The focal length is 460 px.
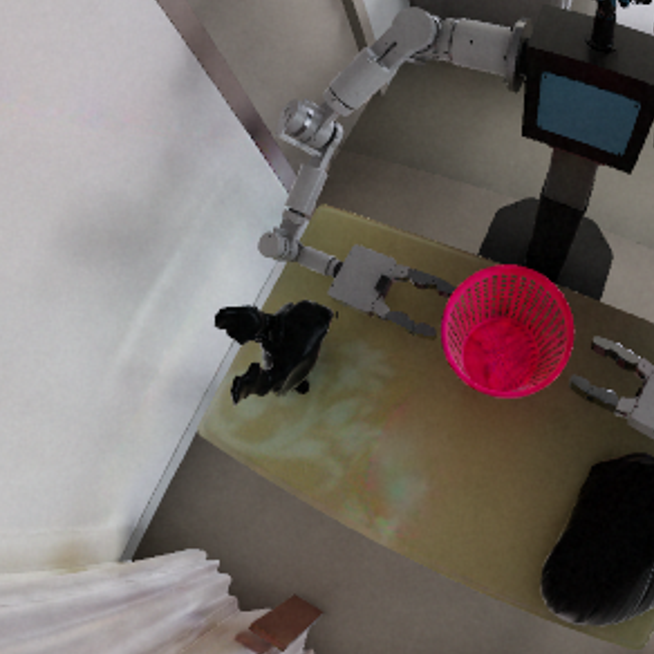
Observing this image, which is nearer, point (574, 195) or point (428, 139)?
point (574, 195)

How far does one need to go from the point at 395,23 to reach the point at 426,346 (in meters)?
0.797

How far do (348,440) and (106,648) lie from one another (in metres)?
0.995

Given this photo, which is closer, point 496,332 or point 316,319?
point 316,319

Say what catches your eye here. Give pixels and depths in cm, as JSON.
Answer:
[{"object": "pink wastebasket", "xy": [493, 370], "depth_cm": 109.5}, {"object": "black bin bag", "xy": [592, 572], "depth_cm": 75.6}]

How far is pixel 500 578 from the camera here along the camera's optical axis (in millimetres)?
941

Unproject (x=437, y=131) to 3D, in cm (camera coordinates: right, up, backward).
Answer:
(59.8, 103.2, -221.7)

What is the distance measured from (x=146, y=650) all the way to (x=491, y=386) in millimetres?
1337

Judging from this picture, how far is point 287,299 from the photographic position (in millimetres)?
1326

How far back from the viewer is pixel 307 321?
938 mm

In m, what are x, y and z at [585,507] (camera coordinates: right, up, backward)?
(0.580, -0.417, -0.864)

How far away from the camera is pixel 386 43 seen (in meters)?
0.885

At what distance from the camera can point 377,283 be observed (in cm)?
108.2

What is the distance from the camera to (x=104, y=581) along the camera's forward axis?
51.27 inches

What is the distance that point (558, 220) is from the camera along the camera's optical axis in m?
1.199

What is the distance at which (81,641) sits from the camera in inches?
37.81

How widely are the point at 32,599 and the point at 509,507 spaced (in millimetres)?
1388

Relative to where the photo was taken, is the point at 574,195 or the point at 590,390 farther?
the point at 574,195
